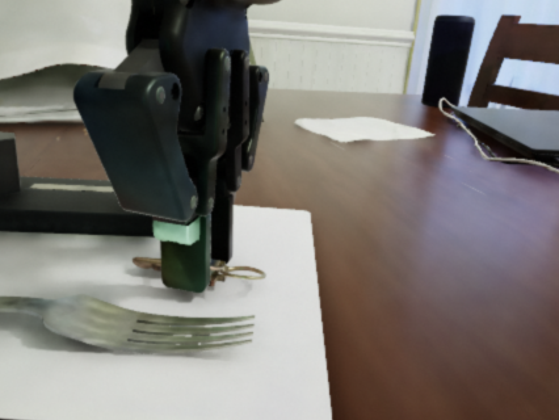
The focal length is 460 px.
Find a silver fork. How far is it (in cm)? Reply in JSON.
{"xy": [84, 318], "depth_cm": 18.5}
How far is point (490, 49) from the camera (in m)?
1.03
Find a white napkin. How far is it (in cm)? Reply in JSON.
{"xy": [362, 131], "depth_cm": 65.6}
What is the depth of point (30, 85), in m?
0.58
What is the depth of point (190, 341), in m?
0.18
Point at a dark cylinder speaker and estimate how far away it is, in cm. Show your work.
Pixel: (457, 46)
Opposite edges: (428, 57), (466, 64)
Apparent span = √((466 - 428)² + (64 - 57)²) = 39 px
Physical span ≈ 7.6 cm
Depth = focal length × physical span / apparent span = 460 × 7.6 / 39 = 89.6 cm
